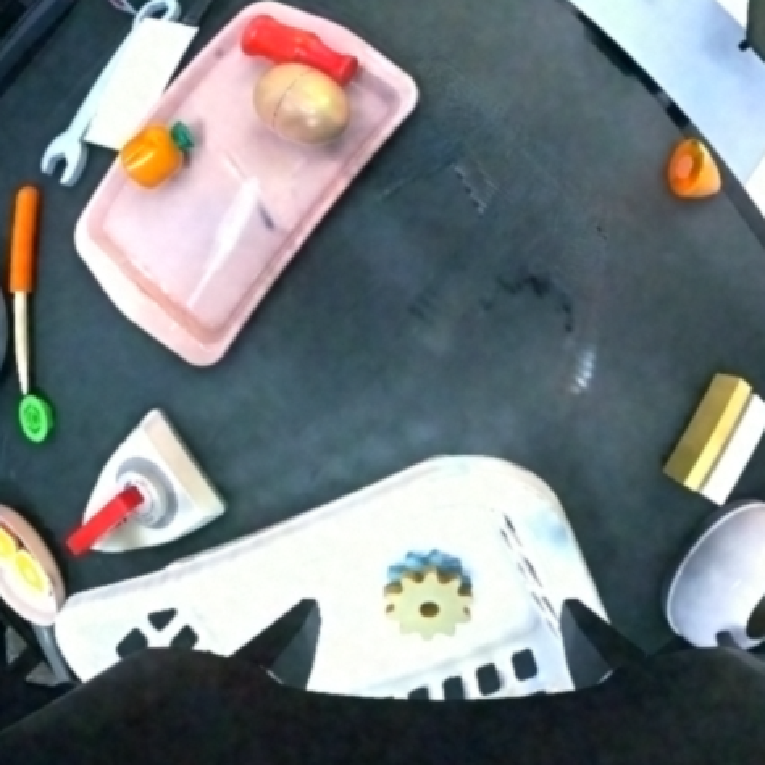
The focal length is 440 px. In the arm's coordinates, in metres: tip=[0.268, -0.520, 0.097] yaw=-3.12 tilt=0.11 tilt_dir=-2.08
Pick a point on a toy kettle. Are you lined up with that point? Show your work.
Toy kettle: at (736, 597)
Spot straight below the gripper: (427, 471)
Error right in the picture ≈ 0.198 m
Error up in the picture ≈ -0.088 m
Picture right, in the arm's axes = (cos(yaw), sin(yaw)) = (cos(-3.12), sin(-3.12)) = (-1.000, -0.022)
Picture up, in the arm's axes = (-sin(yaw), cos(yaw)) = (0.022, -1.000)
Move = error right × picture right + error up × picture up = 0.198 × (-1.000, -0.022) + (-0.088) × (0.022, -1.000) = (-0.200, 0.084) m
Target = tip + move = (0.268, -0.520) + (-0.200, 0.084) = (0.068, -0.436) m
Length of the move = √((-0.200)² + 0.084²) = 0.217 m
Lined up (within 0.02 m)? 0.217 ≥ 0.02, so no
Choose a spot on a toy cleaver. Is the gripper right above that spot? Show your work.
Toy cleaver: at (162, 41)
Spot straight below the gripper: (427, 471)
Error right in the picture ≈ -0.190 m
Error up in the picture ≈ 0.288 m
Picture right, in the arm's axes = (cos(yaw), sin(yaw)) = (cos(-3.12), sin(-3.12)) = (-1.000, -0.022)
Picture up, in the arm's axes = (-sin(yaw), cos(yaw)) = (0.022, -1.000)
Move = error right × picture right + error up × picture up = -0.190 × (-1.000, -0.022) + 0.288 × (0.022, -1.000) = (0.196, -0.284) m
Target = tip + move = (0.268, -0.520) + (0.196, -0.284) = (0.464, -0.804) m
Length of the move = √(0.196² + (-0.284)²) = 0.345 m
Lined up (within 0.02 m)? 0.345 ≥ 0.02, so no
